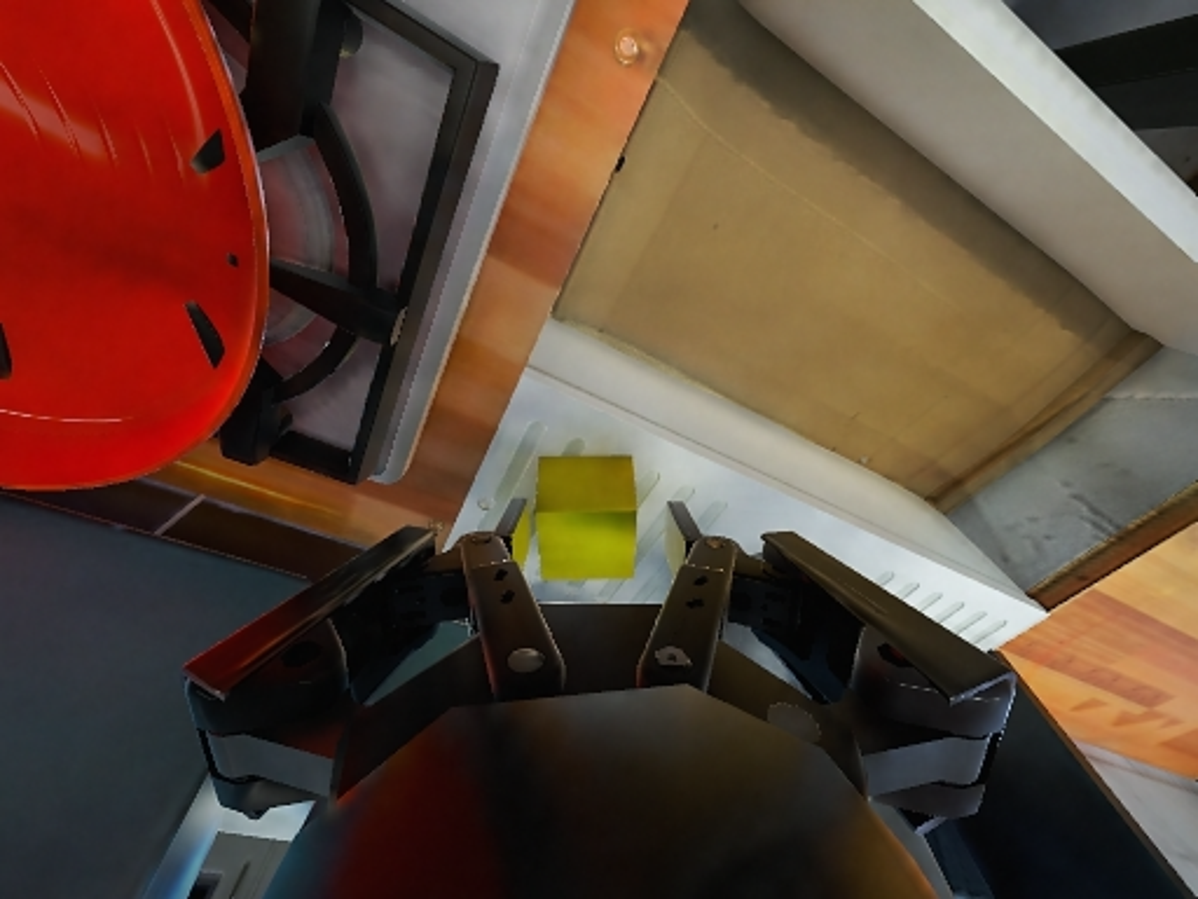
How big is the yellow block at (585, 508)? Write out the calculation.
Physical size ~ 5.3 cm
Edge pixels: (584, 456), (588, 580)
Size in the image = sqrt((588 - 584)**2 + (580 - 456)**2) = 124 px
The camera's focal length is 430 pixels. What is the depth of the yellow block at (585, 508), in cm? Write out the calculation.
Depth = focal length * physical size / size in the image = 430 * 5.3 / 124 = 18.4 cm
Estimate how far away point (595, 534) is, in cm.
17.5
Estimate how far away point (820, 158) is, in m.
0.203
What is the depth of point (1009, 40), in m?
0.127
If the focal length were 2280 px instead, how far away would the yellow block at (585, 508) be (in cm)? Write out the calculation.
Depth = focal length * physical size / size in the image = 2280 * 5.3 / 124 = 97.5 cm
